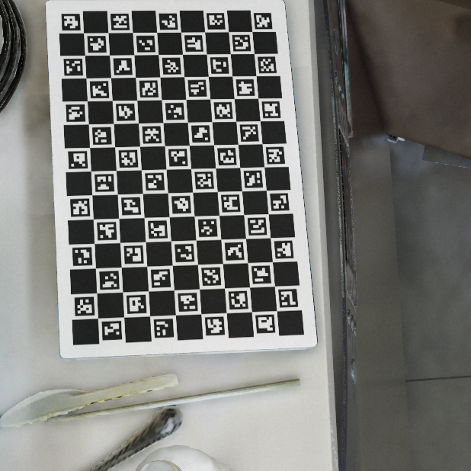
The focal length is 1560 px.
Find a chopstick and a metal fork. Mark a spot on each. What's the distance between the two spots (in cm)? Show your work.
Chopstick: at (246, 389), depth ≈ 121.8 cm
Metal fork: at (156, 427), depth ≈ 122.1 cm
Offset across the image ≈ 7.7 cm
Depth offset = 122.1 - 121.8 = 0.3 cm
Total distance = √(offset across the image² + depth offset²) = √(7.7² + 0.3²) = 7.7 cm
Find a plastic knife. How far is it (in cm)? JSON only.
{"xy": [29, 412], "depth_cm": 124.3}
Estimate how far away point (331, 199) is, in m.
1.305
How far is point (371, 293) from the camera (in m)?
1.631
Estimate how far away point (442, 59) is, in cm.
172.8
